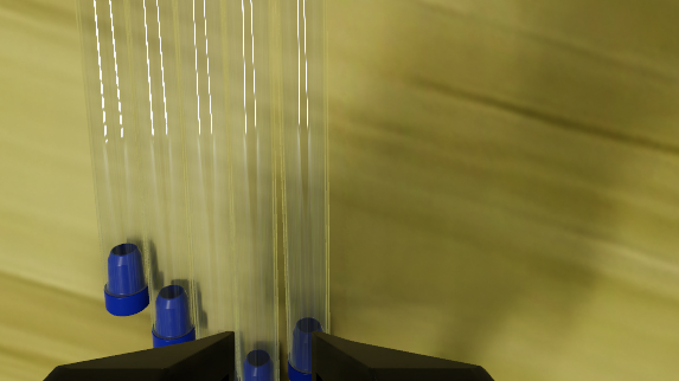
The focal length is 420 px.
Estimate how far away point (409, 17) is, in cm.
13.3
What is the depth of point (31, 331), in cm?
17.2
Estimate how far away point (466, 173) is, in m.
0.145
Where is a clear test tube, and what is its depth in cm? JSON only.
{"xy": [301, 191], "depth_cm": 13.3}
